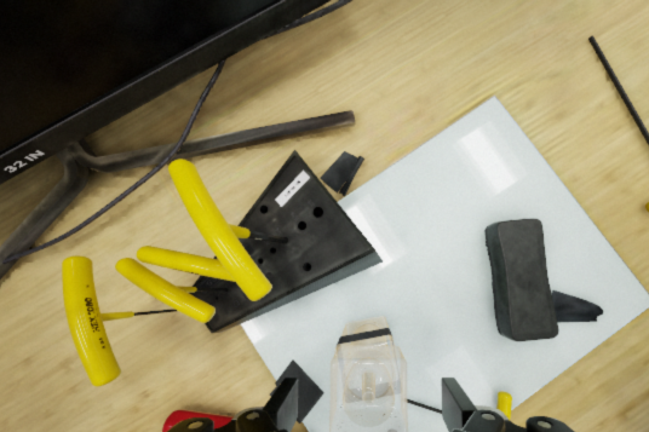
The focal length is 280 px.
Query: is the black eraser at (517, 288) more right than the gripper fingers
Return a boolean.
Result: true
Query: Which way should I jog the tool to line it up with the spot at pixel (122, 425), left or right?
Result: left
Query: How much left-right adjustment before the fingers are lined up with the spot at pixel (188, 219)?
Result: 21.3 cm to the left
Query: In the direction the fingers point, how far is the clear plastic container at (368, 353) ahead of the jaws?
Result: 1.8 cm
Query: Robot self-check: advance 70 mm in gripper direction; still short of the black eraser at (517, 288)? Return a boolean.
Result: true
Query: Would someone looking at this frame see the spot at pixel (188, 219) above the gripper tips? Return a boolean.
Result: true
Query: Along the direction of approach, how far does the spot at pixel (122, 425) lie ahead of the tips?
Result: 15.9 cm
